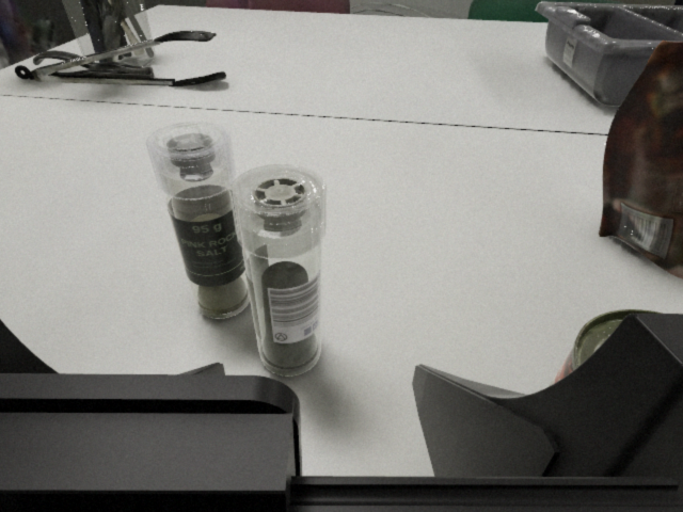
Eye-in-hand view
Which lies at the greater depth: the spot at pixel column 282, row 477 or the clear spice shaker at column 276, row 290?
clear spice shaker at column 276, row 290
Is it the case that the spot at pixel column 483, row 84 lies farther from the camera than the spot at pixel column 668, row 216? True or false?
true
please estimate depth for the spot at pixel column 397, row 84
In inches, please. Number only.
28.5
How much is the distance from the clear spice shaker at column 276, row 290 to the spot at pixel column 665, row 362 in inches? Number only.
7.3
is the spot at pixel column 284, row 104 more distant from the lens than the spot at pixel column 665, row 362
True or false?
true
